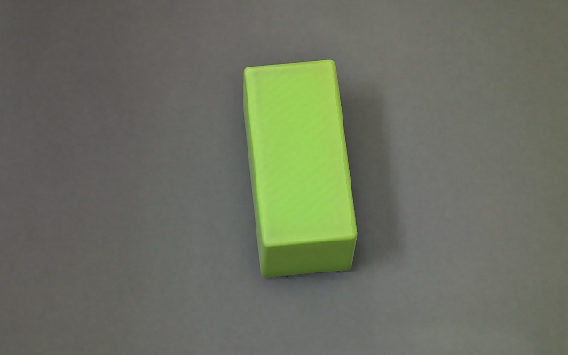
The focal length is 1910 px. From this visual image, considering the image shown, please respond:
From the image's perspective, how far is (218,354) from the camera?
612 millimetres

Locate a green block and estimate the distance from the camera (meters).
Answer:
(295, 194), 0.599 meters

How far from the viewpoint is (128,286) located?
0.62 m

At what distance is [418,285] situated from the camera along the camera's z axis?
622mm

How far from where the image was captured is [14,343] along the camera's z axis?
612 millimetres

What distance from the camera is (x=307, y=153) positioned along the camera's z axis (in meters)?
0.60

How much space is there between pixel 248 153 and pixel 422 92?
0.212 feet

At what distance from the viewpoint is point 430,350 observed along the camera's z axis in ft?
2.02

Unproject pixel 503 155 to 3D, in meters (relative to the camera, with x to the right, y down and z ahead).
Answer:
(0.074, -0.007, 0.640)

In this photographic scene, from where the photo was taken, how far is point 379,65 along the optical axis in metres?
0.65

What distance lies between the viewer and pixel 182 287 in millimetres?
620

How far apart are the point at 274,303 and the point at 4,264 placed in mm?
89

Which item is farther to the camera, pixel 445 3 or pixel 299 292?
pixel 445 3

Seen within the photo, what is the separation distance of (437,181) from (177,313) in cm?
9.8

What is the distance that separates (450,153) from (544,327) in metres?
0.07

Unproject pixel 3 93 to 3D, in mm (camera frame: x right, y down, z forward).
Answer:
(-95, -28, 645)
